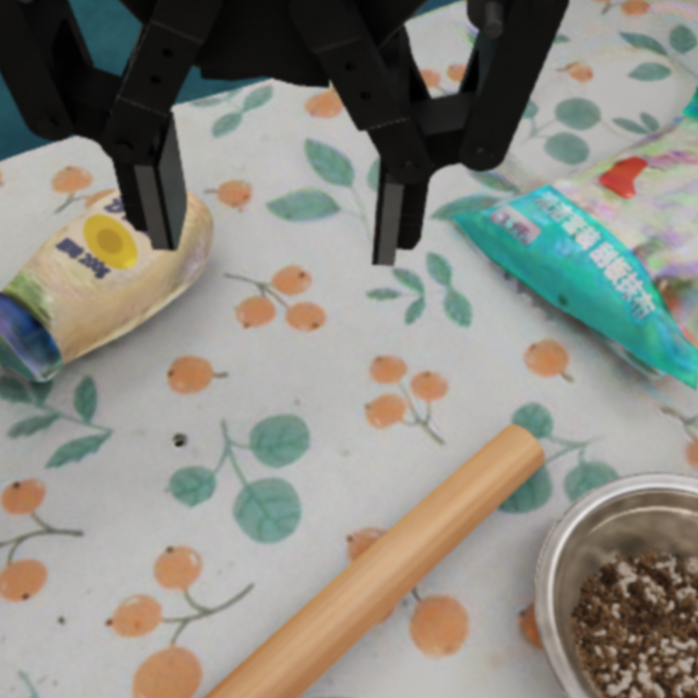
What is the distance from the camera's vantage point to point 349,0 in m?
0.208

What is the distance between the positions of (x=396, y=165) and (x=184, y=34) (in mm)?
65

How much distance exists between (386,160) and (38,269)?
1.047 ft

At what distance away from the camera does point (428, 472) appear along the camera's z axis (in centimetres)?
50.3

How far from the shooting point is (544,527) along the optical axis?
48.7 centimetres

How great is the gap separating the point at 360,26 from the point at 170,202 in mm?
89

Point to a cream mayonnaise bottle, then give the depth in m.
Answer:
[65,275], 0.516 m

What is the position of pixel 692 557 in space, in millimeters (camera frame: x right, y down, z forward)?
(166, 101, 470)

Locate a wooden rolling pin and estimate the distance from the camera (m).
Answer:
(274, 661), 0.422 m

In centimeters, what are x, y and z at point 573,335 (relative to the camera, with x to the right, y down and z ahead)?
(12.9, -0.8, 55.4)

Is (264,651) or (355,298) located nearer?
(264,651)

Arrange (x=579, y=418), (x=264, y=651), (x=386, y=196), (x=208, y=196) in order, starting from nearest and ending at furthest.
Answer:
1. (x=386, y=196)
2. (x=264, y=651)
3. (x=579, y=418)
4. (x=208, y=196)

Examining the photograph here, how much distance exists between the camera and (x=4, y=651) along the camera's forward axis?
0.447m

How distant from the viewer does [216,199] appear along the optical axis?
0.603 m

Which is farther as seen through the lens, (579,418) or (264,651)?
(579,418)

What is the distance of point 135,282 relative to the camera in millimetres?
520

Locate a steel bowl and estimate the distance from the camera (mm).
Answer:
(608, 515), 454 mm

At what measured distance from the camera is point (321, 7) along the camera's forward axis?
205mm

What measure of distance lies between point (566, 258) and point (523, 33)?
0.339 meters

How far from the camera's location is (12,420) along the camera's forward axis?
51.2 centimetres
